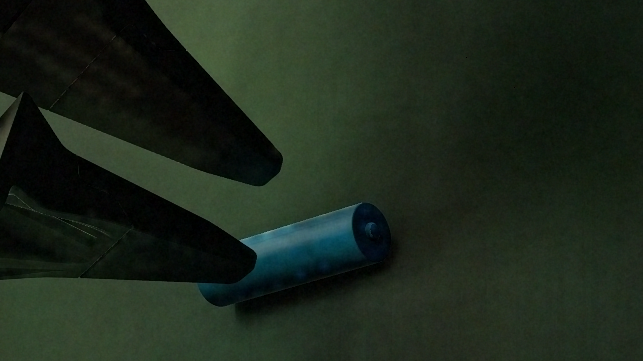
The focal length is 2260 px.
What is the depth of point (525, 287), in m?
0.479
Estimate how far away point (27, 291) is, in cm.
61.5
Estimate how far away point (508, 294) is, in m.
0.481
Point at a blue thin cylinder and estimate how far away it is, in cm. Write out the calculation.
Location: (288, 263)
Edges: (284, 226), (301, 284)
Apparent size = √((301 − 284)² + (284 − 226)²) = 60 px
Real size ≈ 1.4 cm
Depth = focal length × real size / apparent size = 2260 × 1.4 / 60 = 52.7 cm
